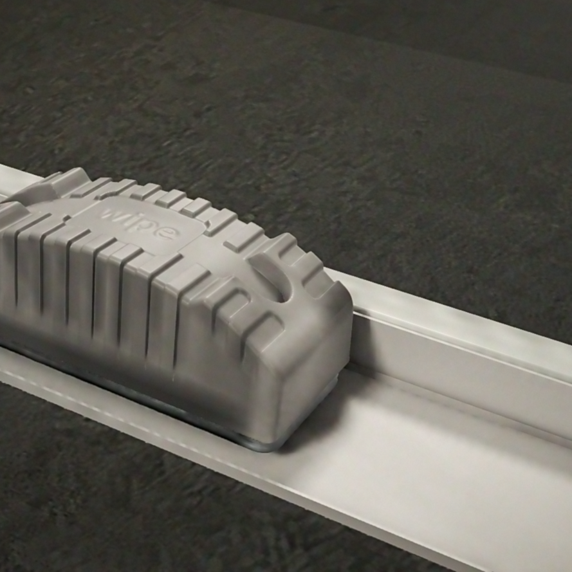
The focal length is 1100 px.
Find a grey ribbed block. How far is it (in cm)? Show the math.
Pixel: (100, 316)
Endpoints: (102, 389), (183, 192)
Span in the image = √((183 - 102)² + (389 - 192)²) = 213 px
Physical span ≈ 7.2 cm
Depth = focal length × physical span / span in the image = 1100 × 7.2 / 213 = 37.2 cm
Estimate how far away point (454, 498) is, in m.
0.33
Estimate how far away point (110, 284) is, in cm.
34.0
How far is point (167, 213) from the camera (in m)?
0.37
